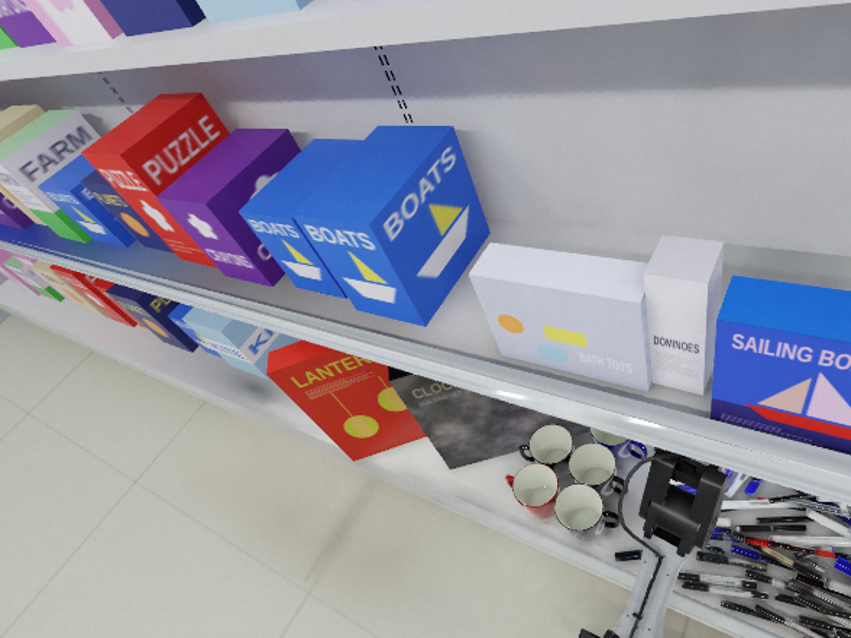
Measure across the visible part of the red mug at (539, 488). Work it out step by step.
True span ≈ 9.5 cm
Edge pixels: (518, 501), (558, 478)
Span in pixels = √((558 - 518)² + (501 - 478)²) = 46 px
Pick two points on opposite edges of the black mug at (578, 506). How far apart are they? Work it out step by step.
True span ≈ 10.5 cm
Edge pixels: (563, 489), (600, 532)
Span in pixels = √((600 - 563)² + (532 - 489)²) = 57 px
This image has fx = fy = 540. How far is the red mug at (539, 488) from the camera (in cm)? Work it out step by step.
Depth = focal length · true span / span in pixels = 540 · 9.5 / 46 = 111.5 cm
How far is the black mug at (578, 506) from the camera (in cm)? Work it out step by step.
Depth = focal length · true span / span in pixels = 540 · 10.5 / 57 = 99.5 cm
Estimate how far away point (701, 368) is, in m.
0.633
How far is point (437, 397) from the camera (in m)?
1.040
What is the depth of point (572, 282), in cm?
62.0
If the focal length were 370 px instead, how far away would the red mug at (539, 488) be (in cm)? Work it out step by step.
Depth = focal length · true span / span in pixels = 370 · 9.5 / 46 = 76.4 cm
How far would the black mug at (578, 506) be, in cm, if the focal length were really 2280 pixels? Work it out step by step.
Depth = focal length · true span / span in pixels = 2280 · 10.5 / 57 = 420.0 cm
